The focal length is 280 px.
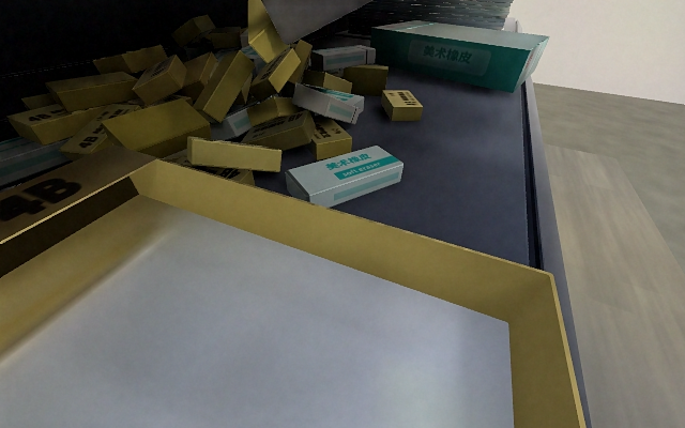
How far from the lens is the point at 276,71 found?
0.575 feet

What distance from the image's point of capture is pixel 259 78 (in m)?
0.180

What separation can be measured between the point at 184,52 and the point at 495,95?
0.267 m

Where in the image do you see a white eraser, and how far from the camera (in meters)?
[361,58], 0.227 meters

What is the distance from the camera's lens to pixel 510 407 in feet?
0.216

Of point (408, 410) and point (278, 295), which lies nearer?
point (408, 410)

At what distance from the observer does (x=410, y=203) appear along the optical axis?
0.128 metres

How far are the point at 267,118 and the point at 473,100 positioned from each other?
188mm

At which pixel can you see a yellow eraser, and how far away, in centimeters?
(267,154), 12.4 centimeters

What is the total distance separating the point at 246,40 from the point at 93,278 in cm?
19.5

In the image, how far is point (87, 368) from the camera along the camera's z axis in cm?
6.9

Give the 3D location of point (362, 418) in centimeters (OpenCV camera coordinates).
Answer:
(0.5, 4.7, 6.3)

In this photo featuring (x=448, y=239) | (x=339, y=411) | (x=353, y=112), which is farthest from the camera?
(x=353, y=112)

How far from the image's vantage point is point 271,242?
0.340ft

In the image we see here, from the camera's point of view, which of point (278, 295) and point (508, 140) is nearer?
point (278, 295)

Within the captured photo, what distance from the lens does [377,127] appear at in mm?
191

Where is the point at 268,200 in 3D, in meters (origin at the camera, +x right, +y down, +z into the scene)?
(-0.025, -0.004, 0.091)

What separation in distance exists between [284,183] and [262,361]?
84 millimetres

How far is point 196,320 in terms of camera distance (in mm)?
79
